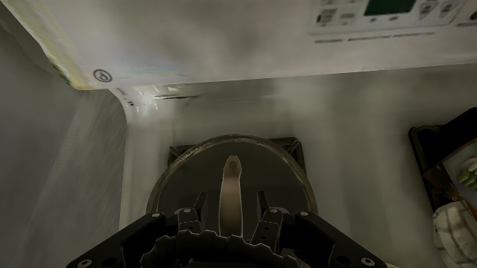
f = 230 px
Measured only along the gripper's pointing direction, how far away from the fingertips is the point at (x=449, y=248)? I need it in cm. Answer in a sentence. Moving straight along its axis, the tool tip reaches the level of the point at (x=449, y=248) after 8.2 cm.
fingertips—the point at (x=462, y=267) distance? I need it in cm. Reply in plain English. Straight-line range from the fingertips to the point at (x=462, y=267): 30.5 cm.
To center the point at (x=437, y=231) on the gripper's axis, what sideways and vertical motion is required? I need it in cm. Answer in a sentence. In the gripper frame, pointing the fingers straight at the point at (x=437, y=231) calls for a shift of 26.7 cm to the right and 8.2 cm down.
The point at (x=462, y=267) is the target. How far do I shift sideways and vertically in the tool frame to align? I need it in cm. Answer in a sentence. The sideways and vertical offset from the gripper's axis to the point at (x=462, y=267) is 27.5 cm to the right and 11.2 cm down.
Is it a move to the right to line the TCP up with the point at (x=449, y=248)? Yes
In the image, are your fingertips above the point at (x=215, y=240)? Yes.
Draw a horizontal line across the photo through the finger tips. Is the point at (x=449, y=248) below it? Yes.
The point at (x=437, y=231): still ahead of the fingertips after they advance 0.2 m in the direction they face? No
